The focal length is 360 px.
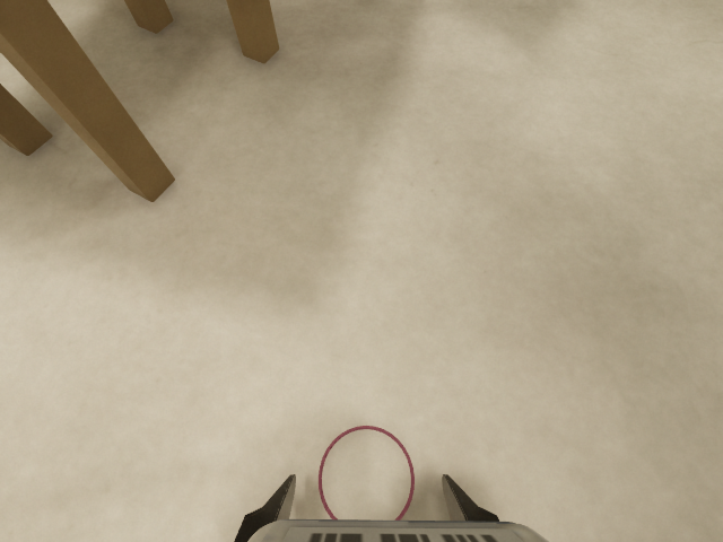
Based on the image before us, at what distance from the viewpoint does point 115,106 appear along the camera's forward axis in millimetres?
198

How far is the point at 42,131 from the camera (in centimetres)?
26.9

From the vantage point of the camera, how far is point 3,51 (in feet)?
0.53

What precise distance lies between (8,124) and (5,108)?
1.0 cm

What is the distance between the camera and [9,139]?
0.25 metres

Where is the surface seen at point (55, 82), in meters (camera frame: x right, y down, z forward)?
(-0.142, -0.088, 0.169)

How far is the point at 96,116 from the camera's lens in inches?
7.56

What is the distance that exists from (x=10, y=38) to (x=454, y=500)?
259 mm

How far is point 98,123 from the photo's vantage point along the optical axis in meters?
0.19

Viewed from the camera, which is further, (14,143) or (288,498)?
(14,143)

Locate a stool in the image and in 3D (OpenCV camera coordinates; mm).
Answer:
(53,59), at (-139, -96, 164)

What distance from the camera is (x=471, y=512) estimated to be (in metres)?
0.13

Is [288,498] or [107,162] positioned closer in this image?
[288,498]

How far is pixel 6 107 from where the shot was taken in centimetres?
24.4

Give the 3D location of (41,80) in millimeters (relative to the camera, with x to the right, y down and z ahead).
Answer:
(-147, -88, 167)

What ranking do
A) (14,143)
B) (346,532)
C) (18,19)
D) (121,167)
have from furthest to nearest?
(14,143)
(121,167)
(18,19)
(346,532)

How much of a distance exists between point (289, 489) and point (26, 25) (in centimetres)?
22.2

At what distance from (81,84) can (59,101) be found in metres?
0.01
